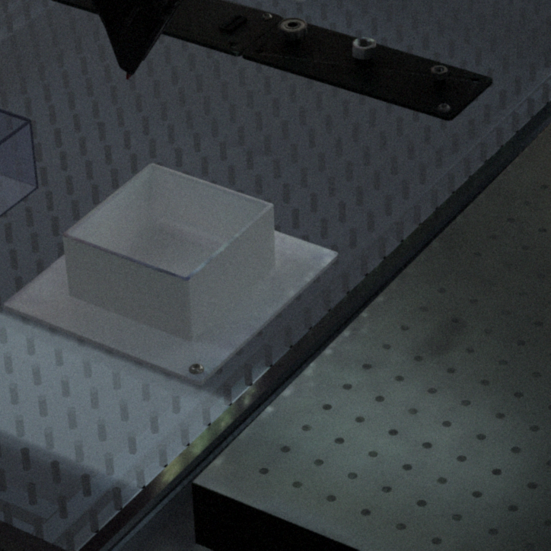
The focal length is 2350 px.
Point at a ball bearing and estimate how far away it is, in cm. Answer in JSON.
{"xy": [295, 32], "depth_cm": 192.0}
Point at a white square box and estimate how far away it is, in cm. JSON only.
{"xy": [190, 239], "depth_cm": 171.1}
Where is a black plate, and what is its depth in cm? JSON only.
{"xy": [412, 77], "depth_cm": 188.5}
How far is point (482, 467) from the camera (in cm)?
147.4
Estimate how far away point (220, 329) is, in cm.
162.4
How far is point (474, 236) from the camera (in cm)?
168.0
